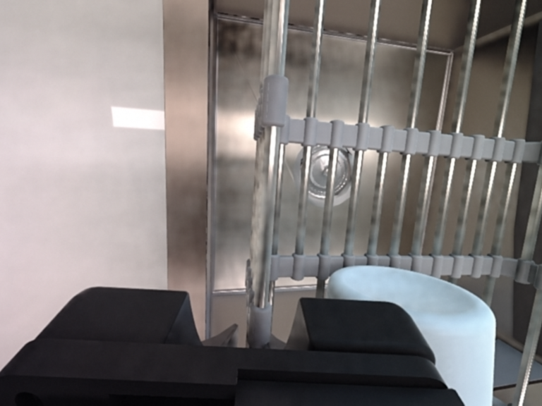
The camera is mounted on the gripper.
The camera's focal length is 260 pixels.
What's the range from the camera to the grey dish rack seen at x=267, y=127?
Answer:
~9.1 cm.
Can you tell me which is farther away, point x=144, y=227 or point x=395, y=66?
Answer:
Point x=395, y=66.
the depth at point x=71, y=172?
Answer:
~14.2 cm.
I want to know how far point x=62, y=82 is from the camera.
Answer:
~13.3 cm.
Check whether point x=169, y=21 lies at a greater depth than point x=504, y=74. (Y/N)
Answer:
N.
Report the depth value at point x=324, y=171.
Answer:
~39.3 cm.
